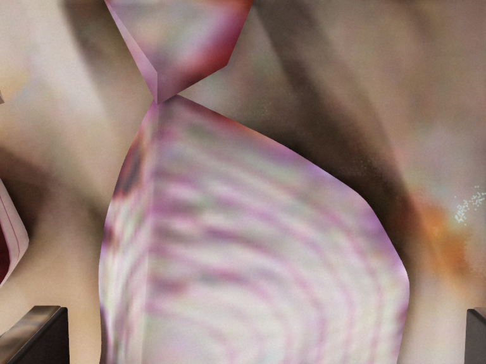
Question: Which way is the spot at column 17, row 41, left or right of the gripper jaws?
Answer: left

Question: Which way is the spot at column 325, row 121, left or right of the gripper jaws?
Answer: right

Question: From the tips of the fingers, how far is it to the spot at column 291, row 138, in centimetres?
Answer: 4.2

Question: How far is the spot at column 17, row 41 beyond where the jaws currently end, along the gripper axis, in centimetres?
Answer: 0.6

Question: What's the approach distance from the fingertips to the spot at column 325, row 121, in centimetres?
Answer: 0.6

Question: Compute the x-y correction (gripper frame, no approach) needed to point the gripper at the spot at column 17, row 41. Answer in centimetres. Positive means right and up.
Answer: [-5.2, 6.1]

